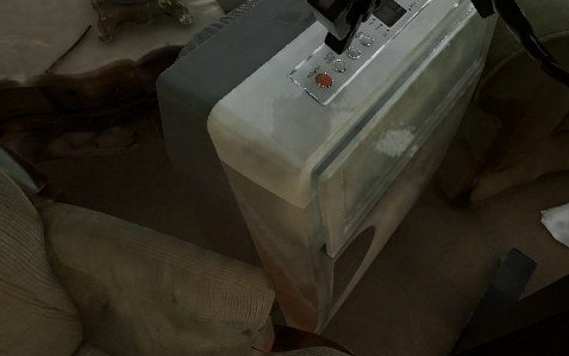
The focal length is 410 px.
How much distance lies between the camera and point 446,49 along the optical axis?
477mm

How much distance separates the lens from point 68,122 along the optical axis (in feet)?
3.19

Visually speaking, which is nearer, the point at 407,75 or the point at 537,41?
the point at 537,41

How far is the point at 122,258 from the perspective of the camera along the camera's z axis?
22.05 inches

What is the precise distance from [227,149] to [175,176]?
3.047 feet

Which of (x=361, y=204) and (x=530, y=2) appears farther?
(x=530, y=2)

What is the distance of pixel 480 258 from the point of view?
115.1 cm

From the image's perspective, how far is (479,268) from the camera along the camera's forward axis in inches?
44.81

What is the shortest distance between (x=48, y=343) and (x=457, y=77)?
27.55 inches

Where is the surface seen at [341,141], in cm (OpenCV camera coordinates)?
(5.9, -3.8, 41.2)

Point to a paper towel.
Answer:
(562, 217)

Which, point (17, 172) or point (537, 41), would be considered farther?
point (17, 172)

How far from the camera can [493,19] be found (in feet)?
1.90

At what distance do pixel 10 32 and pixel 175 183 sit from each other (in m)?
0.58

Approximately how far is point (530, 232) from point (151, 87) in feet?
3.68

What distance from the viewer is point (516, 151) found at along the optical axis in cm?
99.8

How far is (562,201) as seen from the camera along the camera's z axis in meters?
1.24

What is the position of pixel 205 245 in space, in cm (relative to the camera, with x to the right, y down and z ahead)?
(-21.6, 18.7, 117.9)
